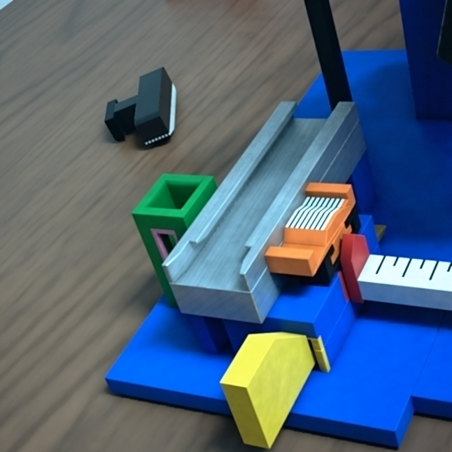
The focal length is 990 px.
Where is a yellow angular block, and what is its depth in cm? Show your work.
Pixel: (262, 381)
Edge pixels: (238, 428), (288, 333)
Size in pixels = √((288 − 238)² + (428 − 333)²) = 107 px
Actual size ≈ 3.6 cm
Distance from the camera = focal length × actual size ÷ size in pixels = 990 × 3.6 ÷ 107 = 33.3 cm
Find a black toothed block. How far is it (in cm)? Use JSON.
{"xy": [152, 89], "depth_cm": 55.1}
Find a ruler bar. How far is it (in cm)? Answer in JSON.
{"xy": [432, 280], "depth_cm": 34.6}
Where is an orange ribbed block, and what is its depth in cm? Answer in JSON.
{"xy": [307, 231], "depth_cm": 35.1}
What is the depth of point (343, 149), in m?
0.40
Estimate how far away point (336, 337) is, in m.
0.36
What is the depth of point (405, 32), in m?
0.45
